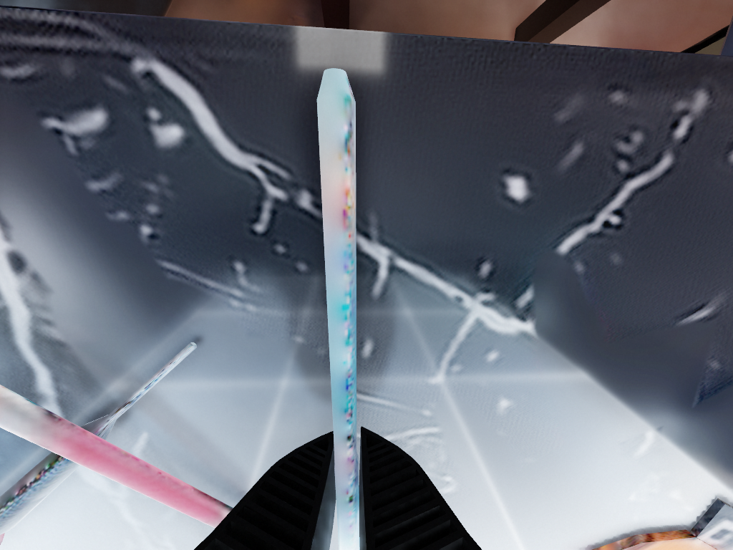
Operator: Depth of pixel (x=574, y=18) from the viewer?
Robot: 45.9 cm
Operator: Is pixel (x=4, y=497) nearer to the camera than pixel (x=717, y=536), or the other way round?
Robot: pixel (x=4, y=497)
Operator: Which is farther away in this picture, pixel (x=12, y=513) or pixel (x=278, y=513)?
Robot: pixel (x=12, y=513)
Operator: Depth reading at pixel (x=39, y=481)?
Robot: 8.8 cm
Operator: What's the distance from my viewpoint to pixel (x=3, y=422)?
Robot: 7.4 cm
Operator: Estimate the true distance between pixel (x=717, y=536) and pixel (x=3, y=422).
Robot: 29.4 cm
